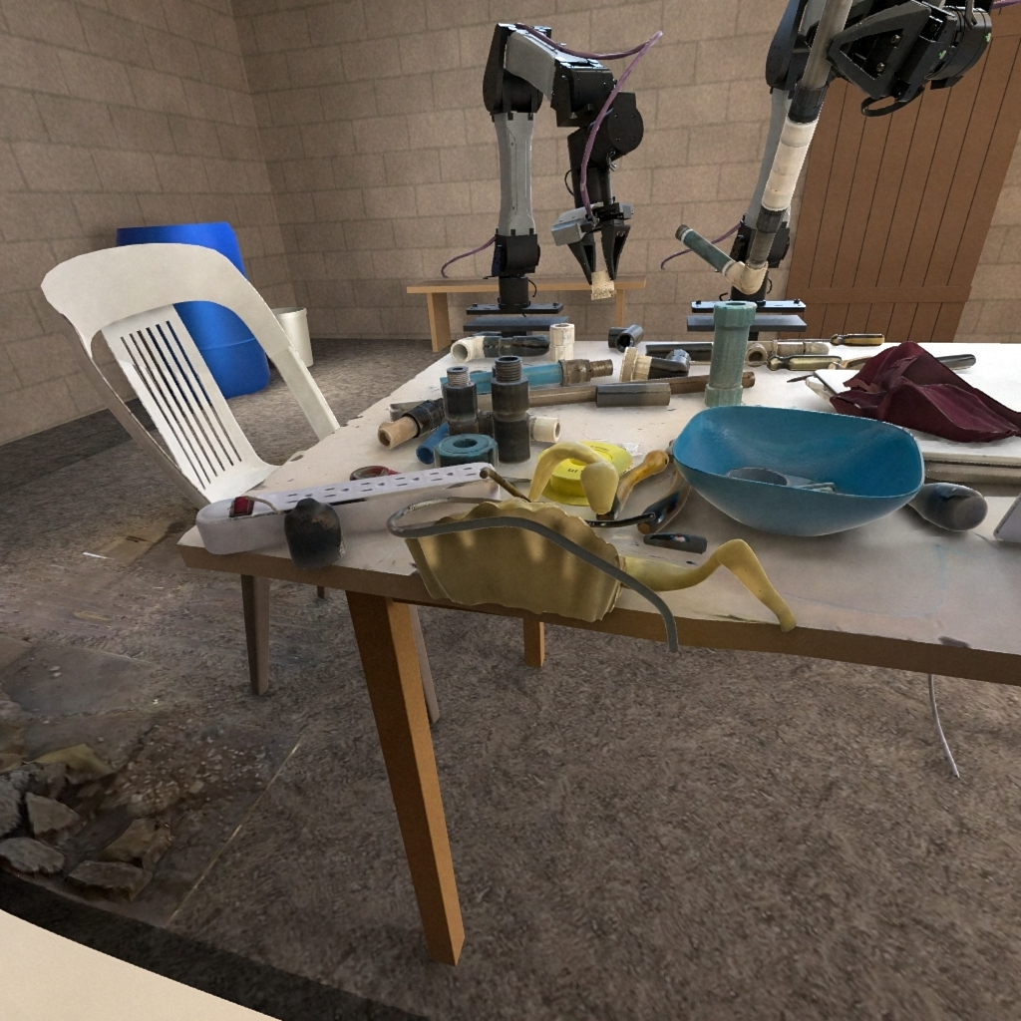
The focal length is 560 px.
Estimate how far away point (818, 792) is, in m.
1.033
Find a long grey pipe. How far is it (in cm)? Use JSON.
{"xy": [810, 103], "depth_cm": 54.7}
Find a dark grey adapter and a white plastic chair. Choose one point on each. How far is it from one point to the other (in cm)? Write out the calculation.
Dark grey adapter: at (504, 382), depth ≈ 52.2 cm
White plastic chair: at (169, 271), depth ≈ 106.1 cm
Gap in the image plane ≈ 72.1 cm
Depth gap = 106.1 - 52.2 = 53.9 cm
Total distance = sqrt(gap in the image plane^2 + depth gap^2) = sqrt(72.1^2 + 53.9^2) = 90.0 cm
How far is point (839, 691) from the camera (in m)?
1.243
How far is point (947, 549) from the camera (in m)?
0.390
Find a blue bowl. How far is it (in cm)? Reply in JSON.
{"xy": [878, 483], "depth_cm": 43.5}
